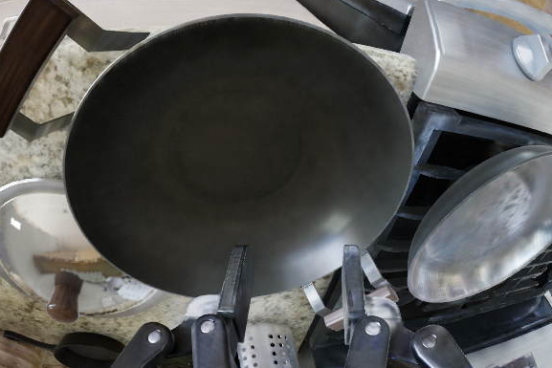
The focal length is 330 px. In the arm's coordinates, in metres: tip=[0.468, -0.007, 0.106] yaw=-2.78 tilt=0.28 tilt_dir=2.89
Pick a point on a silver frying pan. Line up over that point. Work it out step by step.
Silver frying pan: at (472, 254)
Going straight down, the gripper lands at: (259, 99)
Gap right in the picture ≈ 0.272 m
Gap up in the picture ≈ -0.246 m
Picture right, in the arm's axes = (cos(yaw), sin(yaw)) = (cos(-2.78), sin(-2.78)) = (-0.935, -0.354)
Picture up, in the arm's axes = (-sin(yaw), cos(yaw)) = (0.354, -0.935)
Move = gap right * picture right + gap up * picture up = 0.272 * (-0.935, -0.354) + (-0.246) * (0.354, -0.935) = (-0.341, 0.134) m
Target = tip + move = (0.468, -0.007) + (-0.341, 0.134) = (0.127, 0.127) m
Length of the move = sqrt((-0.341)^2 + 0.134^2) = 0.366 m
Already lined up (within 0.02 m)? 0.366 >= 0.02, so no
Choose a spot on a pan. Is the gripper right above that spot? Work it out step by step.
Pan: at (180, 129)
Going straight down, the gripper lands at: (259, 99)
Gap right in the picture ≈ -0.068 m
Gap up in the picture ≈ -0.015 m
Picture right, in the arm's axes = (cos(yaw), sin(yaw)) = (cos(-2.78), sin(-2.78)) = (-0.935, -0.354)
Picture up, in the arm's axes = (-sin(yaw), cos(yaw)) = (0.354, -0.935)
Move = gap right * picture right + gap up * picture up = -0.068 * (-0.935, -0.354) + (-0.015) * (0.354, -0.935) = (0.058, 0.038) m
Target = tip + move = (0.468, -0.007) + (0.058, 0.038) = (0.526, 0.031) m
Length of the move = sqrt(0.058^2 + 0.038^2) = 0.069 m
Lined up (within 0.02 m)? 0.069 >= 0.02, so no
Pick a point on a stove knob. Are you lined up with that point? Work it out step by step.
Stove knob: at (529, 51)
Going straight down, the gripper lands at: (259, 99)
Gap right in the picture ≈ 0.264 m
Gap up in the picture ≈ 0.045 m
Picture right, in the arm's axes = (cos(yaw), sin(yaw)) = (cos(-2.78), sin(-2.78)) = (-0.935, -0.354)
Picture up, in the arm's axes = (-sin(yaw), cos(yaw)) = (0.354, -0.935)
Move = gap right * picture right + gap up * picture up = 0.264 * (-0.935, -0.354) + 0.045 * (0.354, -0.935) = (-0.231, -0.136) m
Target = tip + move = (0.468, -0.007) + (-0.231, -0.136) = (0.237, -0.143) m
Length of the move = sqrt((-0.231)^2 + (-0.136)^2) = 0.268 m
Lined up (within 0.02 m)? 0.268 >= 0.02, so no
